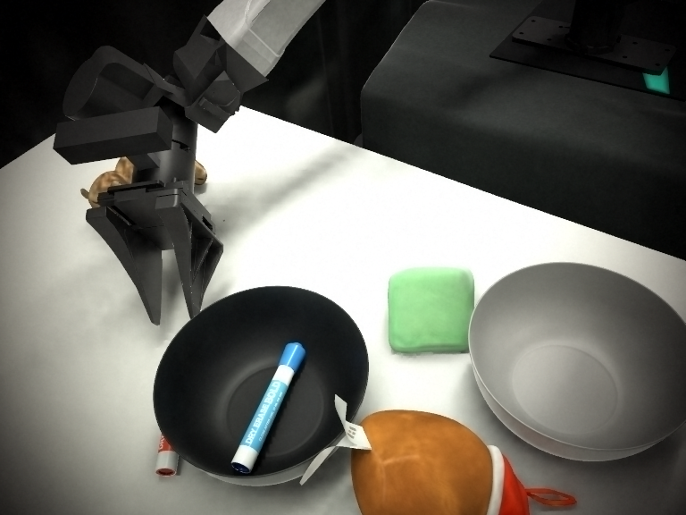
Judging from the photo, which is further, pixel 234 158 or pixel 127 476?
pixel 234 158

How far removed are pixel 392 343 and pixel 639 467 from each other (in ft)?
0.716

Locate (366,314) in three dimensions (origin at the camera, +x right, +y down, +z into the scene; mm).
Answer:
(23, 56, 572)

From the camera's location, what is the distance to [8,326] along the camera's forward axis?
0.600 m

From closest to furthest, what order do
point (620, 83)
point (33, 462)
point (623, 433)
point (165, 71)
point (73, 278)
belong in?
point (623, 433) < point (33, 462) < point (73, 278) < point (620, 83) < point (165, 71)

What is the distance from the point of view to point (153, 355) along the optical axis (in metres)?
0.560

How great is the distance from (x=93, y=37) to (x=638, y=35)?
90.5cm

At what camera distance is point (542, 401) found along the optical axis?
19.23 inches

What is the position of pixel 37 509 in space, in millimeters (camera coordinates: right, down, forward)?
(-248, 204, 469)

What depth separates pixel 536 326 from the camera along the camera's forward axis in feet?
1.737

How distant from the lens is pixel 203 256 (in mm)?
545

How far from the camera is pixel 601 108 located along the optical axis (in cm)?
68.0

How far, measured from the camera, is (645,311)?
1.593 feet

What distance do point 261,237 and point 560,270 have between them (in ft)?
1.054

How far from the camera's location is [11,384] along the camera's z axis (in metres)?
0.552

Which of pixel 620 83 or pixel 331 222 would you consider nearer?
pixel 331 222

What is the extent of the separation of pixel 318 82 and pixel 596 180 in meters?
1.120
